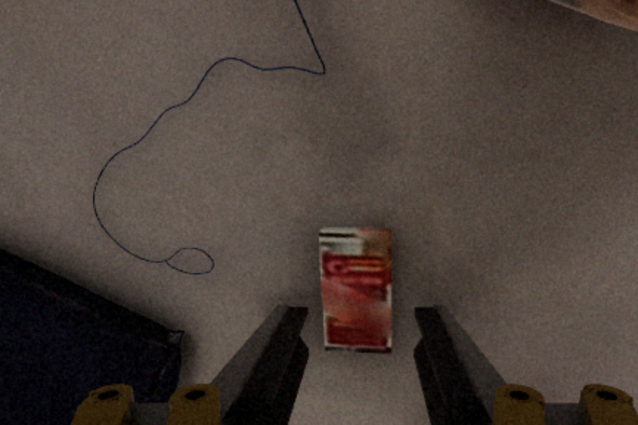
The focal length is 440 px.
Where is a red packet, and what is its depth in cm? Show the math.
Location: (369, 260)
Edge pixels: (322, 291), (391, 290)
Size in the image = sqrt((391 - 322)^2 + (291 - 290)^2) = 69 px
True size ≈ 2.8 cm
Distance = focal length * true size / size in the image = 440 * 2.8 / 69 = 17.9 cm
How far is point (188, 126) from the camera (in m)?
0.15
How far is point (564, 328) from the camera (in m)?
0.19
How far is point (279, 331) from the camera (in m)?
0.14
